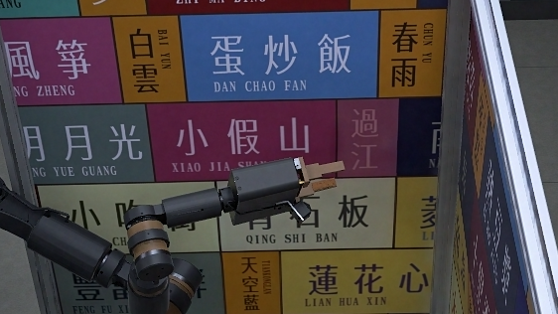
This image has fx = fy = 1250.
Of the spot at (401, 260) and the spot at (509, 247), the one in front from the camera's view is the spot at (509, 247).
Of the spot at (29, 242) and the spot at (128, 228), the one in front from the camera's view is the spot at (128, 228).
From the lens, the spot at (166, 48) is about one hundred ninety-four centimetres away.
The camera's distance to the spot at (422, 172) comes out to two hundred ten centimetres.
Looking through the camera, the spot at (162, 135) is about two hundred five centimetres away.
